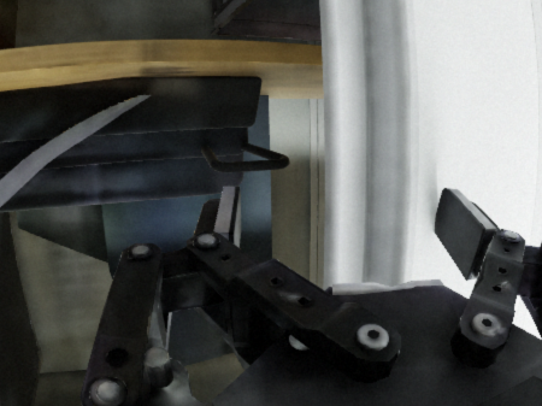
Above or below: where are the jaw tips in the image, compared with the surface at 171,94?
below
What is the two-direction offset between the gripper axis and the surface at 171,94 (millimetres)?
left 148 mm, then down 21 mm
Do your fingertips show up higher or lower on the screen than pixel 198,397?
higher
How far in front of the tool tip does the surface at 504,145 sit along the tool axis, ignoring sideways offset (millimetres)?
114 mm
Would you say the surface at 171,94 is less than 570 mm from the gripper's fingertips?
yes
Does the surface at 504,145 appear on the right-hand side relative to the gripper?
yes
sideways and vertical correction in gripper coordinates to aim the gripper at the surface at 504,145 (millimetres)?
right 169 mm, then down 12 mm
